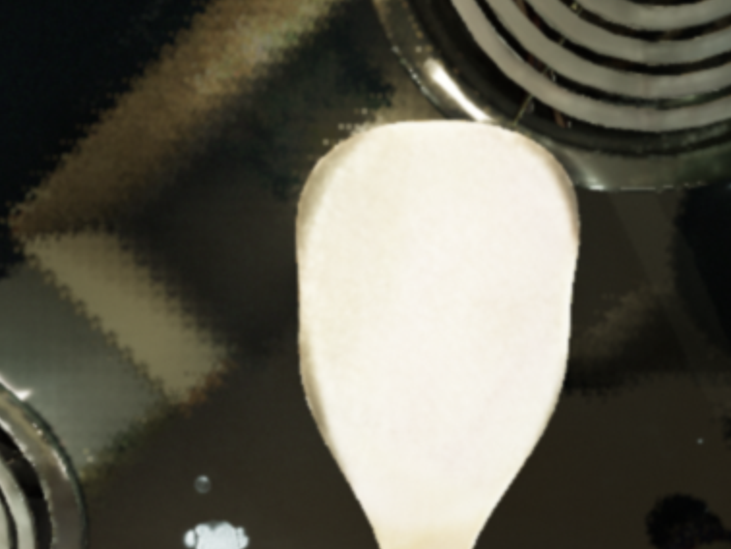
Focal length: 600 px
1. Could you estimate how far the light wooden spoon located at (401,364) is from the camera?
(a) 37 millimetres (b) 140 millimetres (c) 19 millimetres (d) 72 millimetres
b
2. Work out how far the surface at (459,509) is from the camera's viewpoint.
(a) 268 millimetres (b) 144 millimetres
b
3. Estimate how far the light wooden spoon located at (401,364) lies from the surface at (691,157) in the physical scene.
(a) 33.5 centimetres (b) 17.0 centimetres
b
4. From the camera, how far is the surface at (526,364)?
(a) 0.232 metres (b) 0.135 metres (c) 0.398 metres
b
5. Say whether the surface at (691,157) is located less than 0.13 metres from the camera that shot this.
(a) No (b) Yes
a
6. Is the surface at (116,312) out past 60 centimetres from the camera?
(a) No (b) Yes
a
